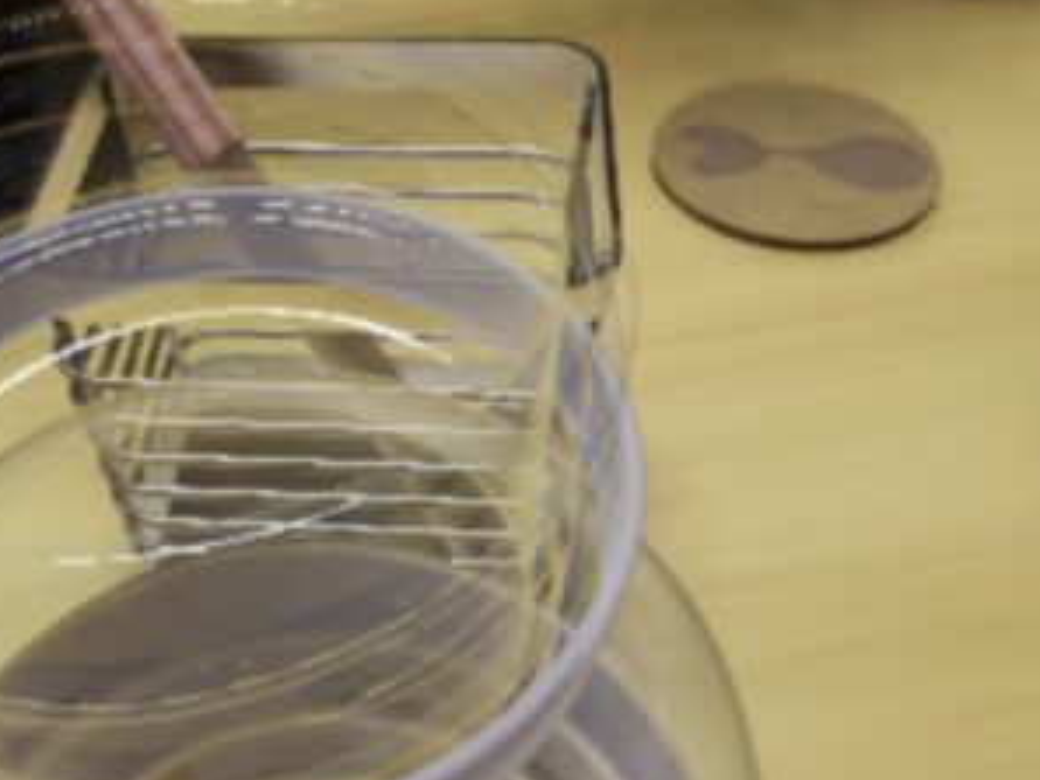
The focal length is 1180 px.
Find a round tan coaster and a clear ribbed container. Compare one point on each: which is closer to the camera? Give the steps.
Round tan coaster: pixel (789, 162), depth ≈ 37.9 cm
Clear ribbed container: pixel (12, 487), depth ≈ 7.4 cm
Compare the depths: 7.4 < 37.9
Answer: clear ribbed container
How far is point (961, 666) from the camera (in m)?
0.26
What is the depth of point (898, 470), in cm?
30.1
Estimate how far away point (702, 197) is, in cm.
36.9
